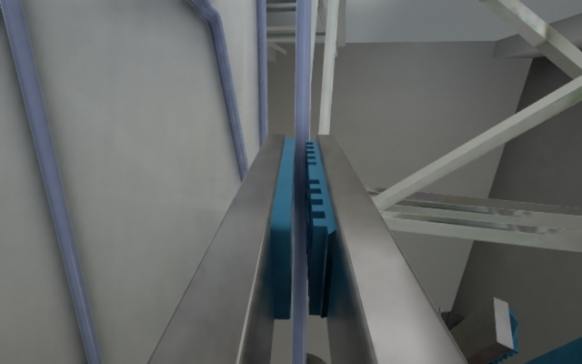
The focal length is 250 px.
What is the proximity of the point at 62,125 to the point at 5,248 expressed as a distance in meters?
0.048

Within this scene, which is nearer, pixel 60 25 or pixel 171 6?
pixel 60 25

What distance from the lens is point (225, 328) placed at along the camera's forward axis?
0.021 m

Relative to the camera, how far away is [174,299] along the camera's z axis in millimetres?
183

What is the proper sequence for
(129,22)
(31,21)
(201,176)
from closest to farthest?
(31,21)
(129,22)
(201,176)

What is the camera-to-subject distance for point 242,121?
0.920ft

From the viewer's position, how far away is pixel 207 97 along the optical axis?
0.205 metres

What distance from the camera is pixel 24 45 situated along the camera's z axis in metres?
0.082

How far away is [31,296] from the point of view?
9.4 centimetres

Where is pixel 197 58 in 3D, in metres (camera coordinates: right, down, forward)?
(-0.070, -0.093, 0.186)

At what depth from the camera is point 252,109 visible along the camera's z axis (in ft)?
1.011

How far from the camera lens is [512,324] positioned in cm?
11.2

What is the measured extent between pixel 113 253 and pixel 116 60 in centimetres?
9.7

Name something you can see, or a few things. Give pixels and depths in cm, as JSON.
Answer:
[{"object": "lilac hanger", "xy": [22, 44], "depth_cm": 8.1}]

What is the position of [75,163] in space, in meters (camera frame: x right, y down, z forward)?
(-0.092, -0.008, 0.106)

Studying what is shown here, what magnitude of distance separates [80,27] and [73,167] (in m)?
0.058

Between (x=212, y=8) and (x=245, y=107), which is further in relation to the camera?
(x=245, y=107)

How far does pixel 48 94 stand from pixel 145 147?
0.171 ft
